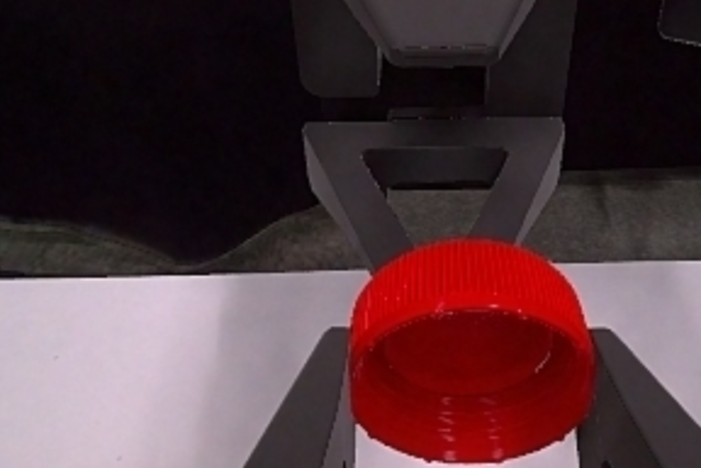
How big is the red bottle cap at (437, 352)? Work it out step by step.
True size ≈ 2.7 cm
Endpoints: (350, 352), (593, 352)
Size in pixels = 593 - 350 = 243 px
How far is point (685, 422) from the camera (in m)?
0.069
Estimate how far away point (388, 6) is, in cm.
10.4
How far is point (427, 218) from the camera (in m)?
1.413
